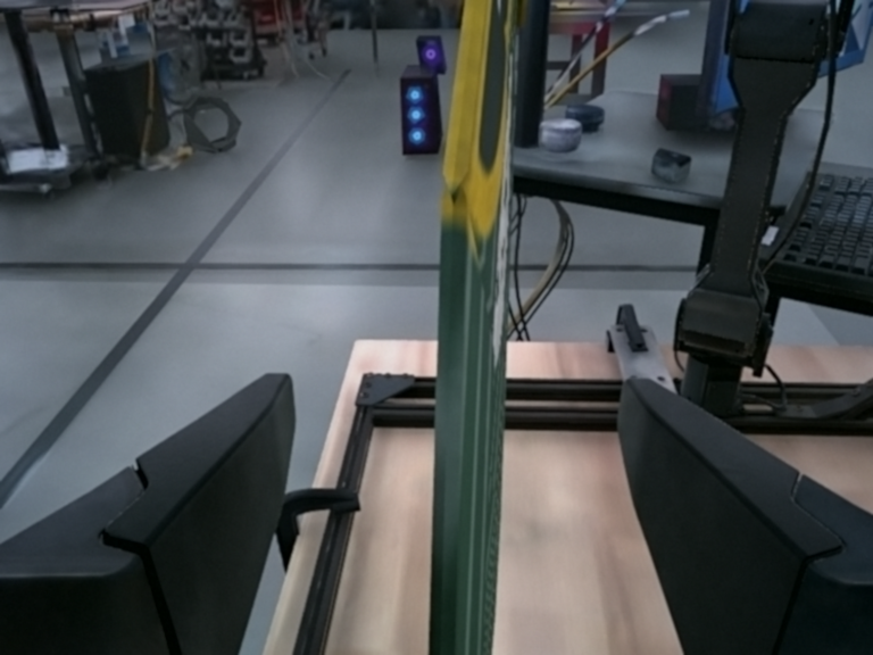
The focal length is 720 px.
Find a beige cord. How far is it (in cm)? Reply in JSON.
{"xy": [540, 287], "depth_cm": 136.2}
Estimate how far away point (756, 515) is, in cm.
7.6
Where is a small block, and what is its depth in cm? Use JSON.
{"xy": [678, 164], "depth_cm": 100.2}
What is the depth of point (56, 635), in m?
0.055
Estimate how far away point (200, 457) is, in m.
0.086
